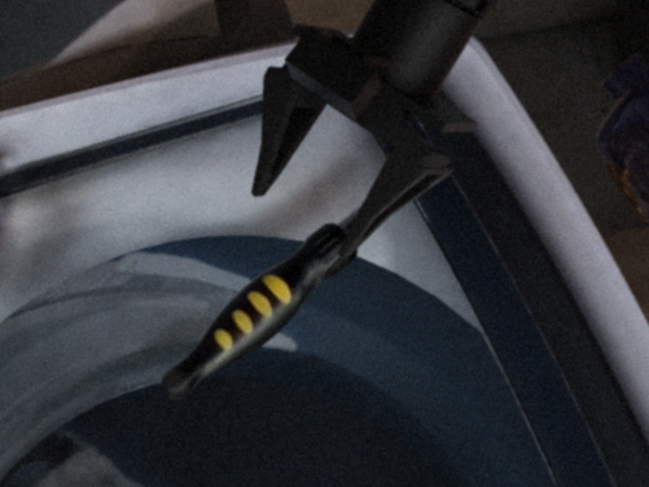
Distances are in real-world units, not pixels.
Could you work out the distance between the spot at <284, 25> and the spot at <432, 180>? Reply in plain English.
Somewhere around 0.296 m.

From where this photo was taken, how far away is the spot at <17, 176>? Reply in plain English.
Depth: 0.993 m.

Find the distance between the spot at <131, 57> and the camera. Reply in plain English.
Depth: 1.080 m.

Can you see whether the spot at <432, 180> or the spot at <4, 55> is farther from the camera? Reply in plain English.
The spot at <4, 55> lies farther out.

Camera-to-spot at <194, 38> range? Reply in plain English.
The spot at <194, 38> sits about 1.118 m away.

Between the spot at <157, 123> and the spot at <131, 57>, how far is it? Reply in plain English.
I'd say 0.086 m.

